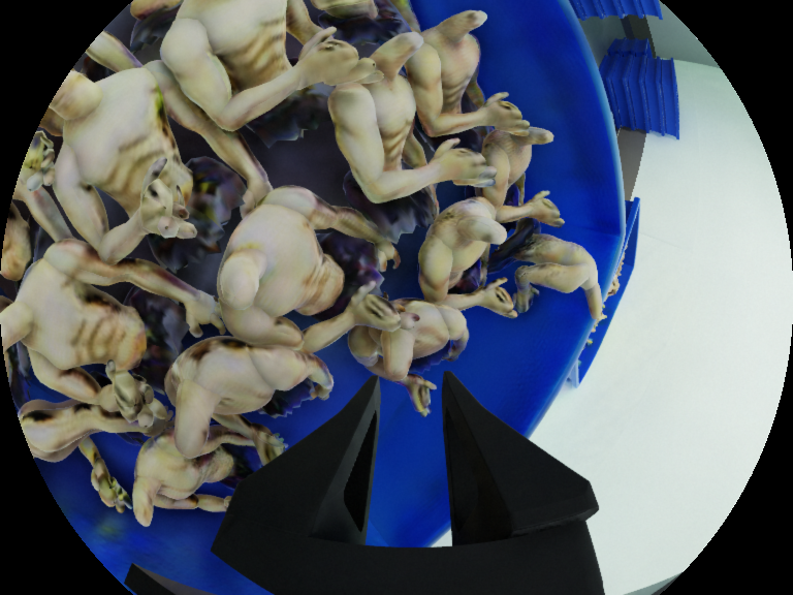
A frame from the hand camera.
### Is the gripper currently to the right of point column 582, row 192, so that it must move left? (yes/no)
No

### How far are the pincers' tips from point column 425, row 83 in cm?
15.4 cm

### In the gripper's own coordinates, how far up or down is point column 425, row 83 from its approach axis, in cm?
13.5 cm up

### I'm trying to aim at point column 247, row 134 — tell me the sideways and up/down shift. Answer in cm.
9.6 cm to the left, 11.3 cm up

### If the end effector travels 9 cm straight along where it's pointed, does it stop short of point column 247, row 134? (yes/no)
No

